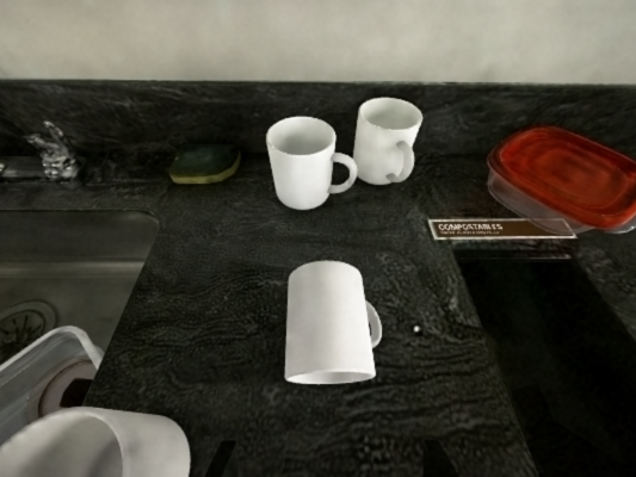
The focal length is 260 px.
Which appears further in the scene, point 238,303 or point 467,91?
point 467,91

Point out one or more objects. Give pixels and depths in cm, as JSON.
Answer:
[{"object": "white mug", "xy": [313, 303], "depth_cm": 19.9}, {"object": "tap handle", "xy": [63, 148], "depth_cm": 29.4}, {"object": "food container", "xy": [531, 206], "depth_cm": 31.4}, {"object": "green yellow sponge", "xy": [191, 163], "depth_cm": 36.6}]

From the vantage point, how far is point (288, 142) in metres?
0.331

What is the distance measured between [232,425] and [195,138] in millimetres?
374

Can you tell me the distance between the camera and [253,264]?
29.5 centimetres

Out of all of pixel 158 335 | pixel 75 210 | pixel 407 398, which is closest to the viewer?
pixel 407 398

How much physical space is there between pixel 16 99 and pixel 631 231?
2.699ft

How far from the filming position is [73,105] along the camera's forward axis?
350 millimetres

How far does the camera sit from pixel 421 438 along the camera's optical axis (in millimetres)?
206

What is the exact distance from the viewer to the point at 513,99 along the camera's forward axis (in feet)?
1.152

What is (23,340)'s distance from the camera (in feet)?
1.311

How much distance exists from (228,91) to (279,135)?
100 millimetres

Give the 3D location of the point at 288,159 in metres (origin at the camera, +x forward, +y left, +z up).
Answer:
(0.272, 0.031, 0.084)

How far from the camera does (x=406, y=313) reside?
26.5 centimetres

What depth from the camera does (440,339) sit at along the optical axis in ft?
0.821

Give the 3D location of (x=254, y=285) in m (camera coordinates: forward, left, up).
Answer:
(0.280, 0.068, -0.051)

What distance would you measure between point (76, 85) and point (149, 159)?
0.369 ft

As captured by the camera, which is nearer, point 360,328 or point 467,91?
point 360,328
